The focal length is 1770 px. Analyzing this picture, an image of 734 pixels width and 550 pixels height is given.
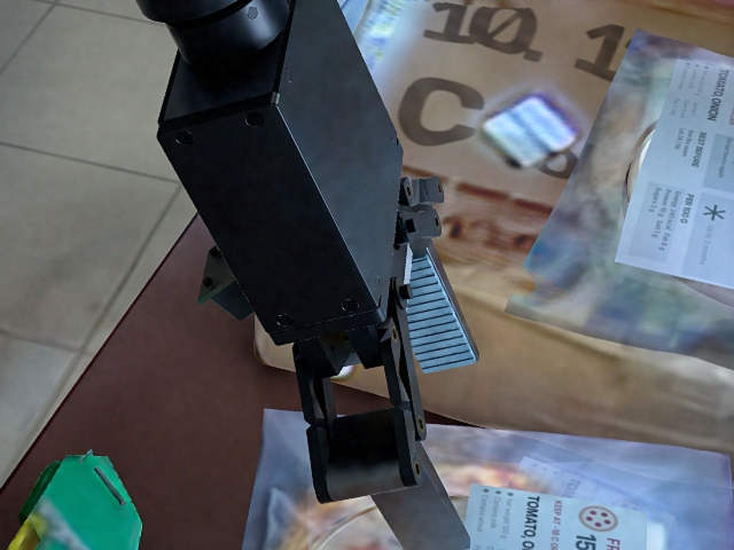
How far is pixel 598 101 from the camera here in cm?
85.5

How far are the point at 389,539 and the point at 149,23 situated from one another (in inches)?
67.36

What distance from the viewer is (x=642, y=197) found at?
788mm

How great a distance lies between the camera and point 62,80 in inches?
88.28

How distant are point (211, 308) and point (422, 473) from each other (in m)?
0.30

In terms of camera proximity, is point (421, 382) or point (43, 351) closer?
point (421, 382)

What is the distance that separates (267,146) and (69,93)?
5.705 feet

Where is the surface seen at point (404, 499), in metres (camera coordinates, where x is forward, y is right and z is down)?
(0.621, 0.013, 0.079)

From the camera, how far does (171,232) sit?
79.94 inches

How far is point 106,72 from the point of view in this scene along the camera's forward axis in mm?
2258

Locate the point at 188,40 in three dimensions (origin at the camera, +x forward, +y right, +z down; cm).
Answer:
(54.2, -5.5, -7.2)

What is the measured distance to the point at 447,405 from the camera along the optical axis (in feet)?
2.64

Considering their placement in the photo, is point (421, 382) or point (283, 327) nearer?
point (283, 327)

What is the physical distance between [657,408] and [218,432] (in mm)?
197

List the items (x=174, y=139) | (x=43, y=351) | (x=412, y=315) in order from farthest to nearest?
(x=43, y=351) > (x=412, y=315) > (x=174, y=139)

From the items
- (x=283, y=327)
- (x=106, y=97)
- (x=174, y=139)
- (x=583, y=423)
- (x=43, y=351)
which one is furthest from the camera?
(x=106, y=97)

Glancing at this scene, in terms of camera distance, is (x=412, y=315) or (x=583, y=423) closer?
(x=412, y=315)

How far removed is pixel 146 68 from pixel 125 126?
12.5 centimetres

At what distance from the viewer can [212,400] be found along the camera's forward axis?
0.82 m

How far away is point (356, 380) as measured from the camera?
0.82 metres

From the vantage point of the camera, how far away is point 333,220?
54.7 cm

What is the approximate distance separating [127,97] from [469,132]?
1436mm

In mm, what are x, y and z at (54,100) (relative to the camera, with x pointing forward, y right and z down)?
(2211, -391, -219)
